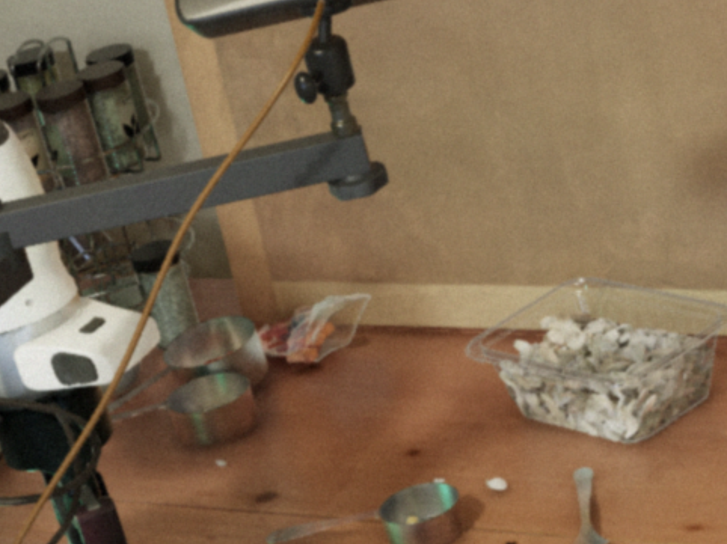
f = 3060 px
1. how far away is the crumpled clear plastic bag located at (325,335) from the camera in this shot
[a] 259 centimetres
[b] 551 centimetres
a
2. Could you estimate how far the metal measuring cup located at (195,428) is from the camera?
[a] 251 centimetres
[b] 141 centimetres
[c] 450 centimetres
a
3. How far from the camera would you say the spot at (128,442) is?
[a] 537 centimetres
[b] 256 centimetres
b
4. Estimate the camera's range to the spot at (113,287).
[a] 144 centimetres
[b] 287 centimetres
[c] 574 centimetres
[d] 72 centimetres
b
5. Along the viewing direction, how far away is the spot at (65,451)?
[a] 98 centimetres
[b] 200 centimetres
b
6. From the viewpoint of this shot, is the spot at (595,455) under 300 centimetres away?
[a] No
[b] Yes
b
